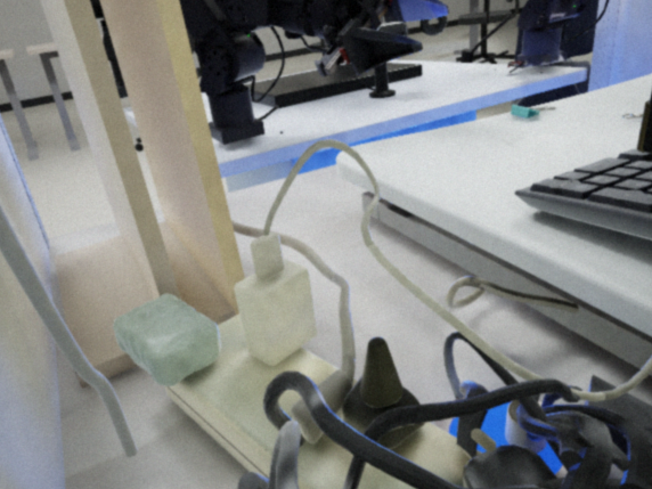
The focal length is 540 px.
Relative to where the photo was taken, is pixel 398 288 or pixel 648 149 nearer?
pixel 648 149

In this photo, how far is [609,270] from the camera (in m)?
0.280

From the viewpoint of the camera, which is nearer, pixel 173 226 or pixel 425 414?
pixel 425 414

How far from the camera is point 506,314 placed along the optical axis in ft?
1.173

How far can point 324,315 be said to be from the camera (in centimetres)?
38.0

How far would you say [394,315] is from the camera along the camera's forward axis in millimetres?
371

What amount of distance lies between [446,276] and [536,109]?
0.867 feet

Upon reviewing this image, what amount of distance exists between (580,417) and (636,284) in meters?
0.095

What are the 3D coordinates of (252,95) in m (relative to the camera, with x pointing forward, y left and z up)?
(0.779, 0.107, 0.218)

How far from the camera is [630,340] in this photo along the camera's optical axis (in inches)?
11.56

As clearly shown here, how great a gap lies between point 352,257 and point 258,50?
40.7cm

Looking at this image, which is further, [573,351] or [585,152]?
[585,152]

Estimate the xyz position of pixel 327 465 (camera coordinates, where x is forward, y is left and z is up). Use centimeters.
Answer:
(22.0, -0.1, -9.1)

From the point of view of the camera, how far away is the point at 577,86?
1727 millimetres

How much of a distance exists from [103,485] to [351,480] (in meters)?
0.186

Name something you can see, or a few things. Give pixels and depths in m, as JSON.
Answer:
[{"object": "white charger", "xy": [269, 307], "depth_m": 0.267}]

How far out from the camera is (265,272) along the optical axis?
0.269 m

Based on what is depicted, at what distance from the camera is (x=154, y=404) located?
0.314 m
